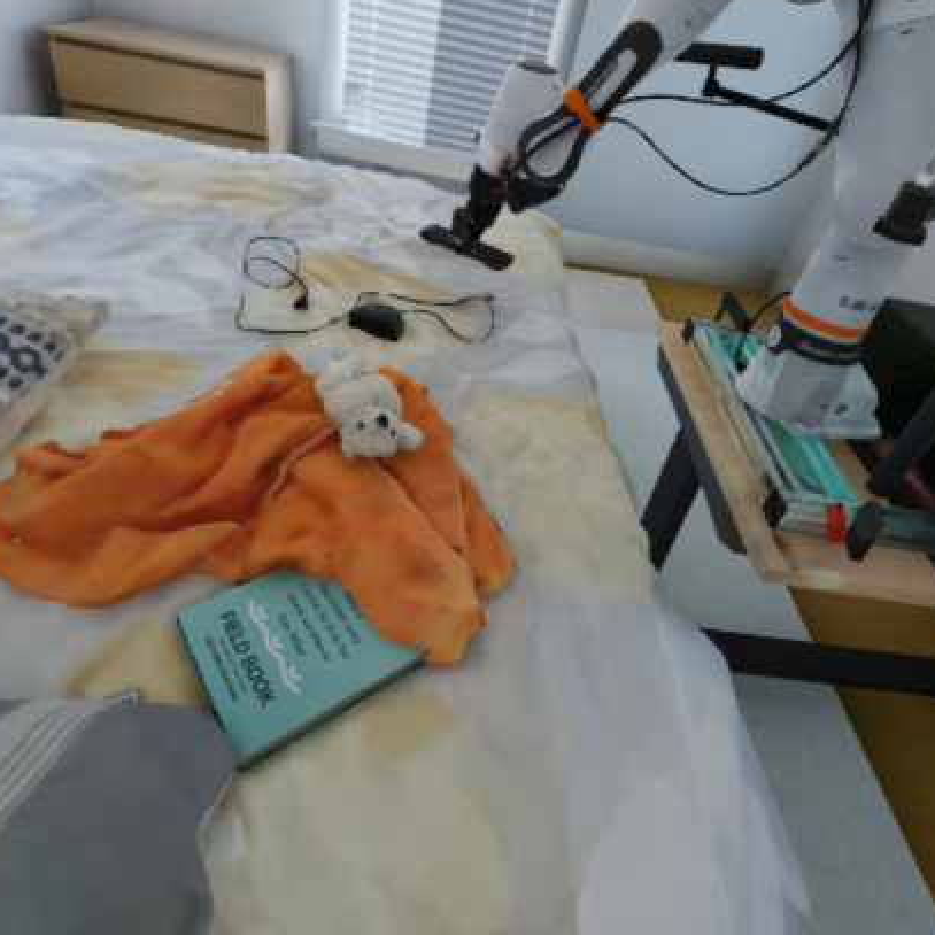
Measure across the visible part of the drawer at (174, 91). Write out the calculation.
Actual size: about 80.1 cm
Opposite edges: (55, 70), (268, 108)
Apparent size = sqrt((268 - 55)^2 + (108 - 70)^2) = 216 px
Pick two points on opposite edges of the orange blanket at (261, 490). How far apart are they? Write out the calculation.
Actual size: about 52.4 cm
Opposite edges: (14, 452), (500, 528)
Apparent size = sqrt((500 - 14)^2 + (528 - 452)^2) = 492 px
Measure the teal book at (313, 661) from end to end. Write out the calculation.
Actual size: about 15.6 cm
Opposite edges: (275, 572), (337, 716)
Apparent size = sqrt((337 - 275)^2 + (716 - 572)^2) = 157 px
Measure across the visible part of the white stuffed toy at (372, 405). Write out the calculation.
Actual size: about 9.0 cm
Opposite edges: (333, 423), (399, 393)
Apparent size = sqrt((399 - 333)^2 + (423 - 393)^2) = 72 px
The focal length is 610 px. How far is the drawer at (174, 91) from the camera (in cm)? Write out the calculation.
Depth = focal length * actual size / apparent size = 610 * 80.1 / 216 = 226.2 cm
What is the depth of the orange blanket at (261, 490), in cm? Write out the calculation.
Depth = focal length * actual size / apparent size = 610 * 52.4 / 492 = 65.0 cm
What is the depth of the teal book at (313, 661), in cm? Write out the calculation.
Depth = focal length * actual size / apparent size = 610 * 15.6 / 157 = 60.6 cm
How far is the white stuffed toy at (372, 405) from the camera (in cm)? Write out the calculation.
Depth = focal length * actual size / apparent size = 610 * 9.0 / 72 = 76.2 cm
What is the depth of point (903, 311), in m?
1.046
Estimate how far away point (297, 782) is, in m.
0.475
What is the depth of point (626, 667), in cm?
60.6
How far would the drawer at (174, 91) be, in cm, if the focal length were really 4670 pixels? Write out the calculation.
Depth = focal length * actual size / apparent size = 4670 * 80.1 / 216 = 1731.8 cm
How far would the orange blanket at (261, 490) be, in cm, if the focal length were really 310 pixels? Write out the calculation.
Depth = focal length * actual size / apparent size = 310 * 52.4 / 492 = 33.0 cm
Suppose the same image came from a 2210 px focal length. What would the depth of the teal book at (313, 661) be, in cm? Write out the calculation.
Depth = focal length * actual size / apparent size = 2210 * 15.6 / 157 = 219.6 cm
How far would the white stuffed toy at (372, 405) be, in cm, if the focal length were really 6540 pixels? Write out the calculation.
Depth = focal length * actual size / apparent size = 6540 * 9.0 / 72 = 817.5 cm
